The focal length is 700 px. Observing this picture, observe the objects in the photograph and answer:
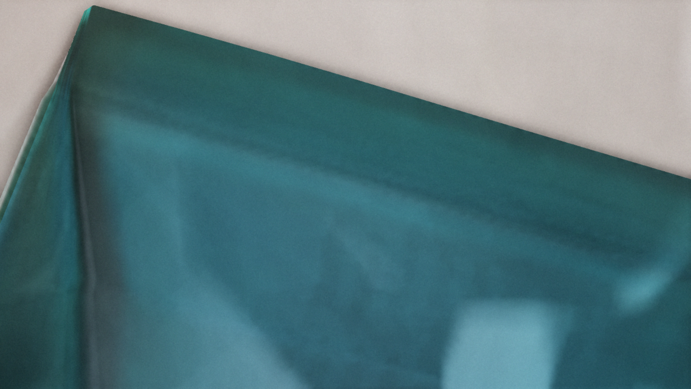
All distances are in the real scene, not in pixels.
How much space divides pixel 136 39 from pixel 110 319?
63 mm

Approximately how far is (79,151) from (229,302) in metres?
0.05

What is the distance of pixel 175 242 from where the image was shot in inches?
6.07

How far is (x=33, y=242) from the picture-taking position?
14.1 centimetres

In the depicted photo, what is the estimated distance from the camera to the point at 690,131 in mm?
155

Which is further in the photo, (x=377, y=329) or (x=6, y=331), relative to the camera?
(x=377, y=329)

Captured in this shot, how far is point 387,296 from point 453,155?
3.4 cm

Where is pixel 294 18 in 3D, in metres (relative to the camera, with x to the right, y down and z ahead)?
(-0.011, -0.038, 0.151)

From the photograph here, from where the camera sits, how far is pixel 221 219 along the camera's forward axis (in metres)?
0.15

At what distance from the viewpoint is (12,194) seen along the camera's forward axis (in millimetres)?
134

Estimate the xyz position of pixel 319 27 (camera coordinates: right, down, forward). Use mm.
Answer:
(-6, -36, 151)

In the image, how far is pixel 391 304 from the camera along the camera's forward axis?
156 millimetres

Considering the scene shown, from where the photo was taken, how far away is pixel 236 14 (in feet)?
0.49

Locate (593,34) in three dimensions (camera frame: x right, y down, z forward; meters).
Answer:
(0.054, -0.035, 0.151)

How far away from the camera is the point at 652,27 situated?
15.1 cm

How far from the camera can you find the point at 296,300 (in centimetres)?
15.7

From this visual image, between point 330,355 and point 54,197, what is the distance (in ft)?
0.23

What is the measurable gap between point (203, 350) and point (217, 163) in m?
0.04

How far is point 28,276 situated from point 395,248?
0.08 metres
